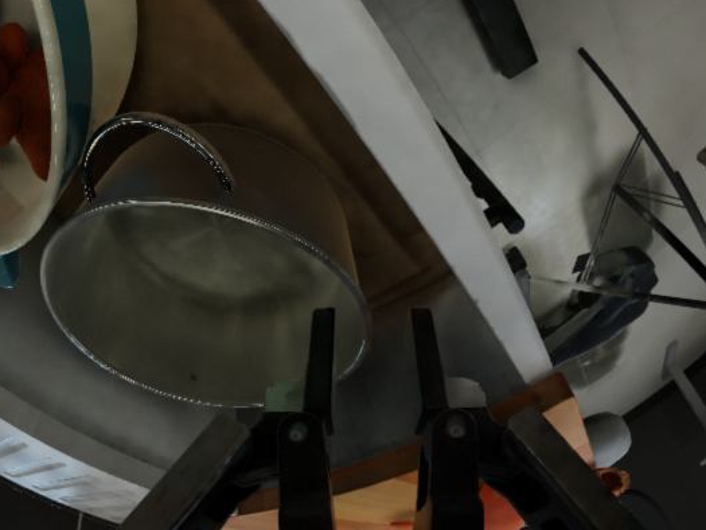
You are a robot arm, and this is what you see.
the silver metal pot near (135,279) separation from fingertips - 12 centimeters
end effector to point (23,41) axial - 2 centimeters
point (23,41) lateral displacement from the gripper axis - left: 11 centimeters
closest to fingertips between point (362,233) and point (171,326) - point (362,233)
